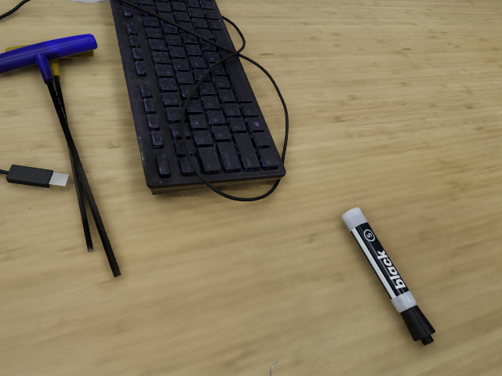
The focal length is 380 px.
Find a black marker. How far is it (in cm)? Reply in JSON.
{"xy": [391, 280], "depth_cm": 31.0}
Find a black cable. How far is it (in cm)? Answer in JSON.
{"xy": [223, 194], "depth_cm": 30.3}
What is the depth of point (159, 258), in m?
0.29
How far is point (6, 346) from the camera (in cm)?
23.9
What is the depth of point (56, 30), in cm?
40.0
